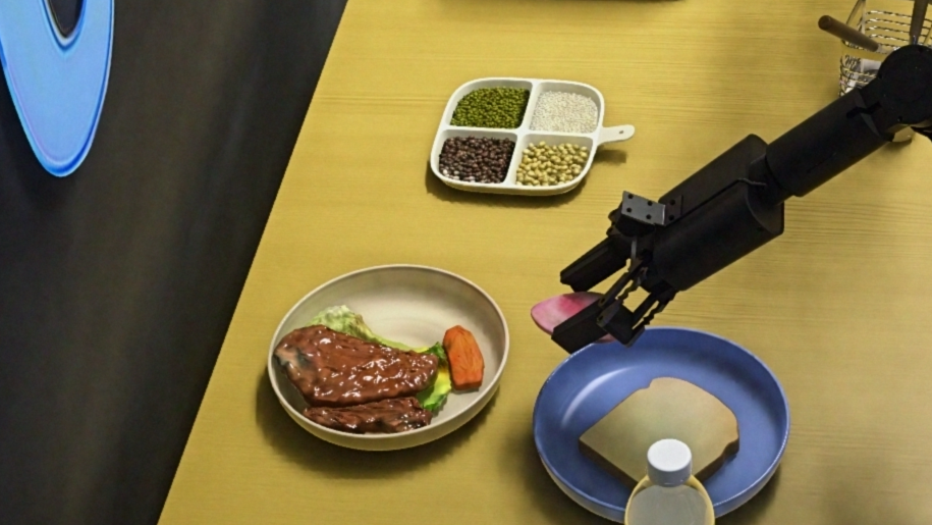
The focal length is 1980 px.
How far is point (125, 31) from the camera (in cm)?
161.8
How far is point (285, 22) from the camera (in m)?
2.30
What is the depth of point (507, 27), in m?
2.07
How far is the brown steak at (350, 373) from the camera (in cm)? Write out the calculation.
True span ≈ 13.1 cm
Edge pixels: (273, 353), (419, 392)
Apparent span = √((419 - 273)² + (392 - 353)²) = 151 px
Depth = focal length · true span / apparent span = 1980 · 13.1 / 151 = 171.8 cm
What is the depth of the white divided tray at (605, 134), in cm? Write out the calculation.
True span ≈ 17.9 cm
Edge pixels: (437, 132), (619, 141)
Apparent span = √((619 - 437)² + (141 - 132)²) = 182 px
Depth = focal length · true span / apparent span = 1980 · 17.9 / 182 = 194.7 cm
